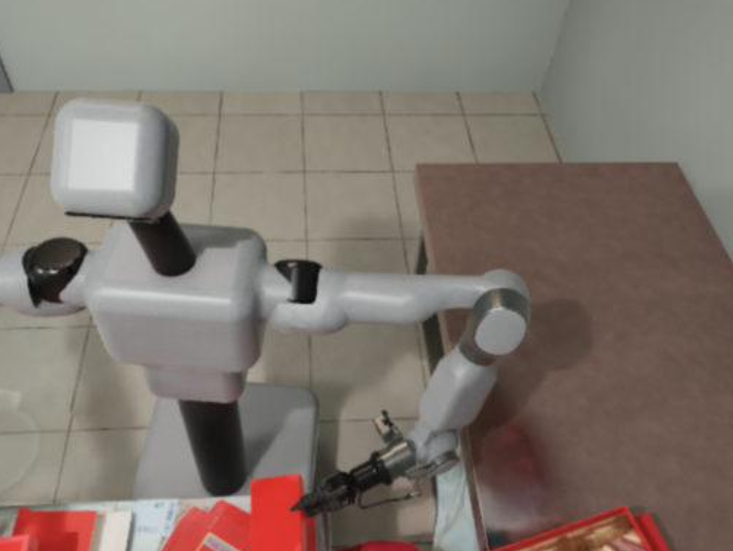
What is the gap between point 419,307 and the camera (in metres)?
1.12

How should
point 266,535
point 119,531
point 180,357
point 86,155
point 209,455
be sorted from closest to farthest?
point 86,155 → point 180,357 → point 266,535 → point 119,531 → point 209,455

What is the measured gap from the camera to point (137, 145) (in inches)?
32.92

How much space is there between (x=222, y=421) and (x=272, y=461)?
0.43 meters

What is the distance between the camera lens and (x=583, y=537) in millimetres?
1264

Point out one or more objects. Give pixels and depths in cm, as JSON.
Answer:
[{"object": "red box", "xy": [272, 496], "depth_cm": 130.7}]

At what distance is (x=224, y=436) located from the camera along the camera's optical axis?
5.069ft

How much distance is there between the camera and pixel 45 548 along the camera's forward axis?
1.31 metres

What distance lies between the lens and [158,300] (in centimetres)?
107.9

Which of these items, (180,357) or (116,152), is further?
(180,357)

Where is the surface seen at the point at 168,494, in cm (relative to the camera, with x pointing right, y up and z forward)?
(-52.7, -58.1, 179.8)

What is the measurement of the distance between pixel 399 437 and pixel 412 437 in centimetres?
2.9

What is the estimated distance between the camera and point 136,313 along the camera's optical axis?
1087 millimetres

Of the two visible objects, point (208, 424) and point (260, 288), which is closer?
point (260, 288)

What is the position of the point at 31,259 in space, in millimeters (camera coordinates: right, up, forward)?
(-562, 27, 1110)

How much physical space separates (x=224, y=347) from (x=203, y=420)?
37.3 cm

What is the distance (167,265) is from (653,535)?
105.7 centimetres

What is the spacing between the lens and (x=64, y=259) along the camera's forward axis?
1114 millimetres
